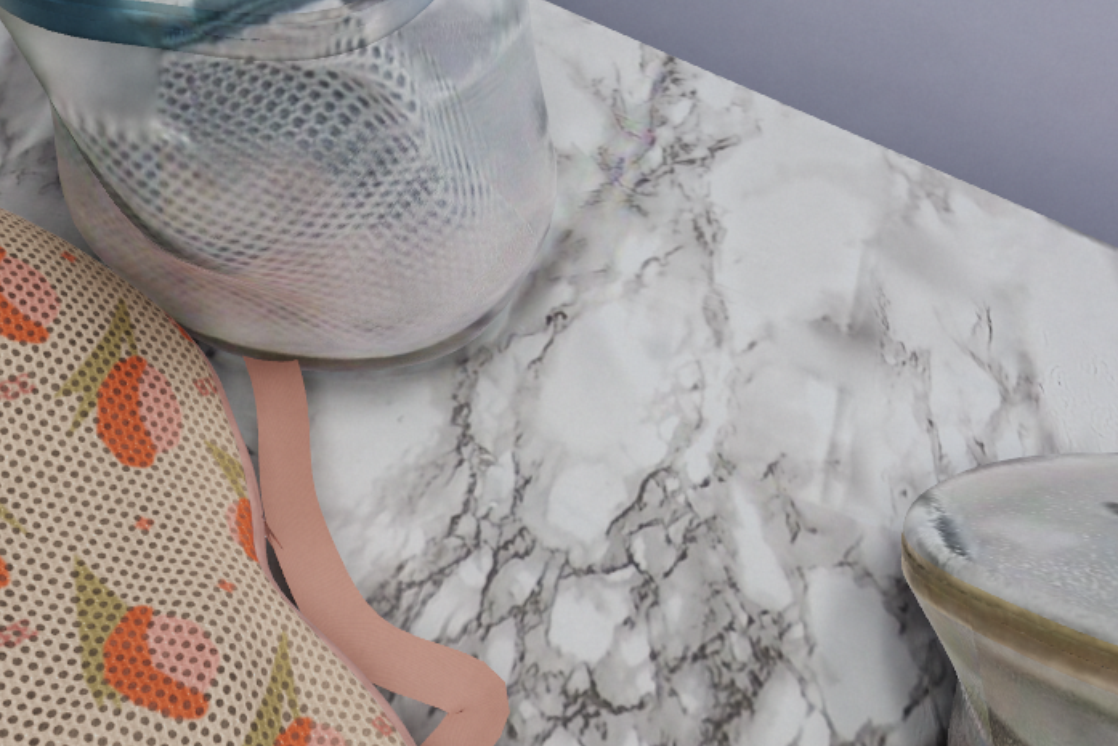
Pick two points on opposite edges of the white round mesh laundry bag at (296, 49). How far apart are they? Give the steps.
Actual size ≈ 14.4 cm
Edges: (43, 86), (530, 15)
Size in pixels = sqrt((530 - 43)^2 + (86 - 15)^2) = 492 px
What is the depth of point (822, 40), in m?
0.60
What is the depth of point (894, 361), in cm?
48.6
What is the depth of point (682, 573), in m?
0.40
